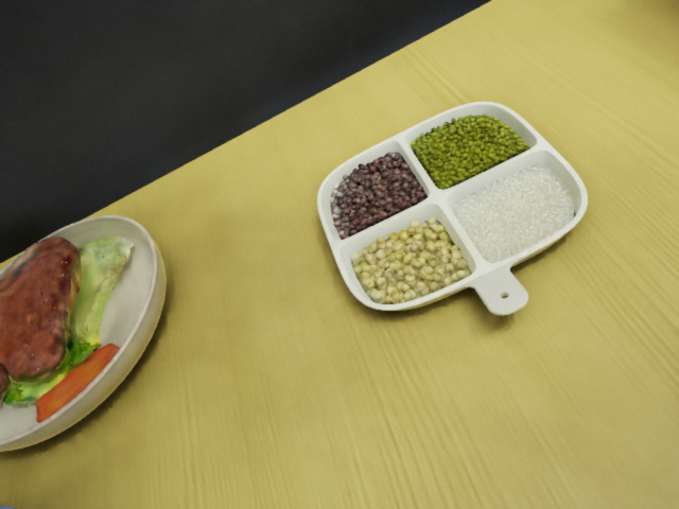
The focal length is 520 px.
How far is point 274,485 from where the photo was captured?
0.30 metres

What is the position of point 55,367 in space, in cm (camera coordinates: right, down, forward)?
(-21.6, 8.6, 39.7)

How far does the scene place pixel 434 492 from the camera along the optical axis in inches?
10.40

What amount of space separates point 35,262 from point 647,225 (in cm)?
47.3

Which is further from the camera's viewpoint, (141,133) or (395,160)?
(141,133)

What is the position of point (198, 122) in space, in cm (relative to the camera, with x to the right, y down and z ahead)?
(-16.2, -15.3, 60.2)

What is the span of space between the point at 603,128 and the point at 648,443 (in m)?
0.22

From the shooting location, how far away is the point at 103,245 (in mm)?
481

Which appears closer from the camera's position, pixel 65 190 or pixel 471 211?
pixel 471 211

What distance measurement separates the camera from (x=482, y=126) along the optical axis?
0.39 metres

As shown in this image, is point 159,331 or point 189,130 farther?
point 189,130

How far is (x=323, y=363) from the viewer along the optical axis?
0.34m

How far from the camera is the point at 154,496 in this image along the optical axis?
0.32 metres

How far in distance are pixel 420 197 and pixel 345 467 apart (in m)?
0.19

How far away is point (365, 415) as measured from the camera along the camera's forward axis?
0.30m

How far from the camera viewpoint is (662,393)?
25.4cm

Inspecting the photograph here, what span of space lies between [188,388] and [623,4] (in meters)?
0.47
